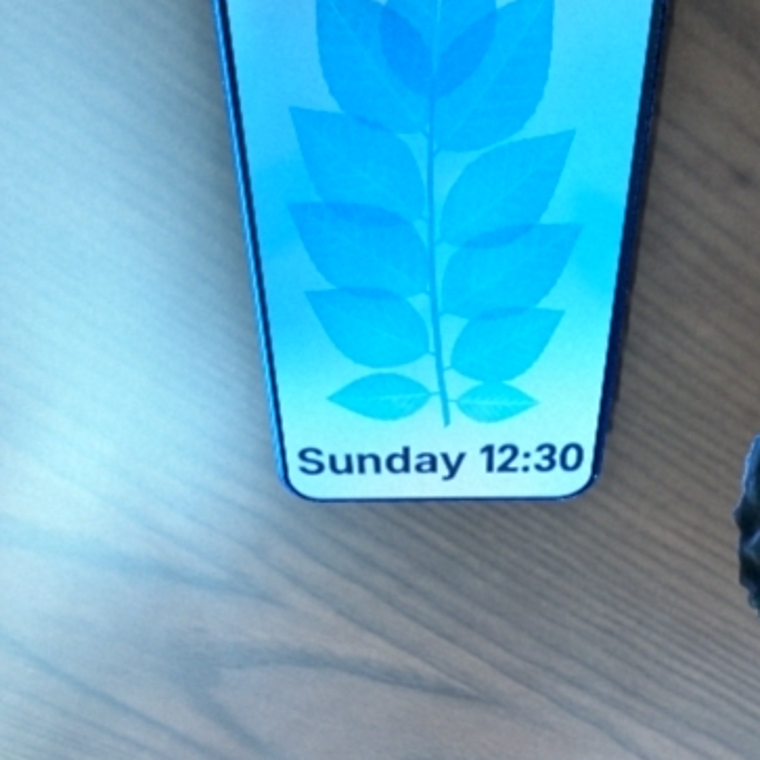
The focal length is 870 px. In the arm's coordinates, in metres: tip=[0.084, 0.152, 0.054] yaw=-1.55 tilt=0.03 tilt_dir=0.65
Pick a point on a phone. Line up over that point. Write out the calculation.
Phone: at (428, 279)
Going straight down, the gripper lands at: (347, 186)
Gap right in the image ~ 0.016 m
Gap up in the image ~ -0.020 m
Image right, in the arm's axes = (cos(yaw), sin(yaw)) = (cos(-1.55), sin(-1.55)) = (0.021, -1.000)
Image up, in the arm's axes = (-sin(yaw), cos(yaw)) = (1.000, 0.021)
Move = gap right * image right + gap up * image up = 0.016 * (0.021, -1.000) + (-0.020) * (1.000, 0.021) = (-0.020, -0.016) m
Goal = tip + move = (0.084, 0.152) + (-0.020, -0.016) = (0.064, 0.136) m
Length of the move = sqrt((-0.020)**2 + (-0.016)**2) = 0.026 m
Lined up before the move (within 0.02 m)? 0.026 >= 0.02, so no
